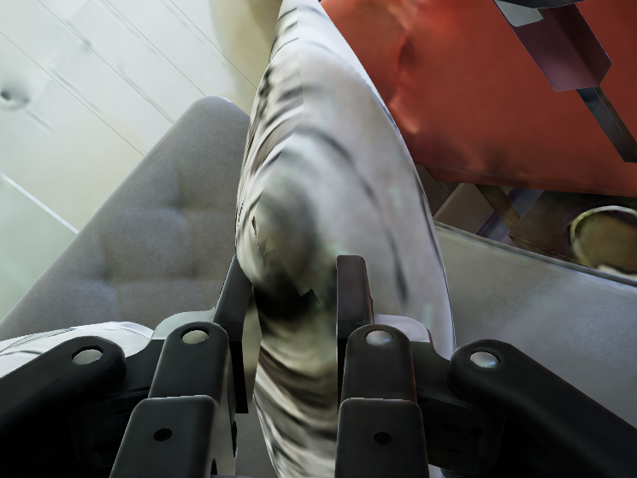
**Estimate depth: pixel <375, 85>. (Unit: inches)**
about 34.7 inches

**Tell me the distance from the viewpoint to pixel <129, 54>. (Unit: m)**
about 1.025 metres

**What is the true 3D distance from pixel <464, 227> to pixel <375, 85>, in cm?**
about 59.2 centimetres

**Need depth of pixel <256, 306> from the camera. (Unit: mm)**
about 135 millimetres

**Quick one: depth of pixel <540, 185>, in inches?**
about 31.3 inches

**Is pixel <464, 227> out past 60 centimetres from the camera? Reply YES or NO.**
YES

